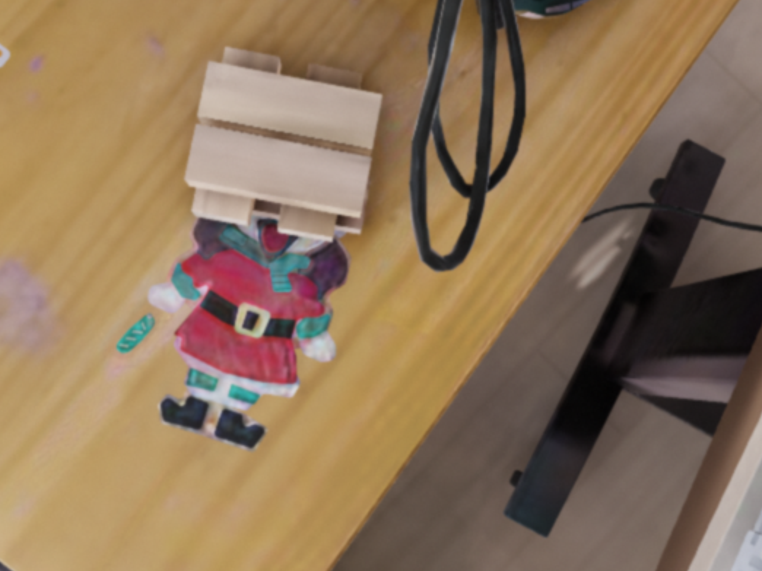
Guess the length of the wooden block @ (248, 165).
7.5 cm
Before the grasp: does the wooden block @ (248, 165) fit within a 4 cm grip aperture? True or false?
True
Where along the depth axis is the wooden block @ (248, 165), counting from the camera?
38.7 cm
